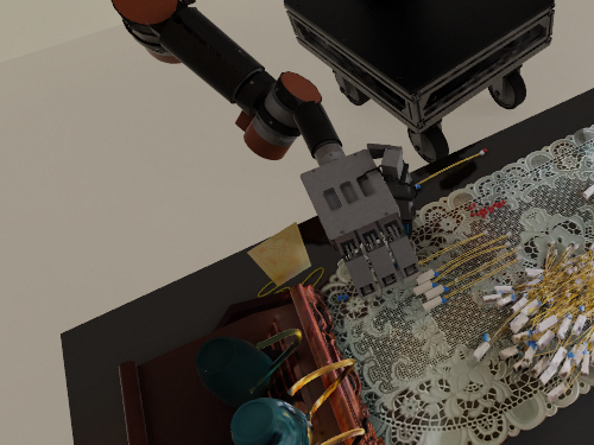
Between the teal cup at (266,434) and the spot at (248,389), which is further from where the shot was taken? The spot at (248,389)
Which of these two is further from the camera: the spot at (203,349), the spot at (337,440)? The spot at (203,349)
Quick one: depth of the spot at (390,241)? 26.3 in
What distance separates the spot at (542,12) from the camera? 47.9 in
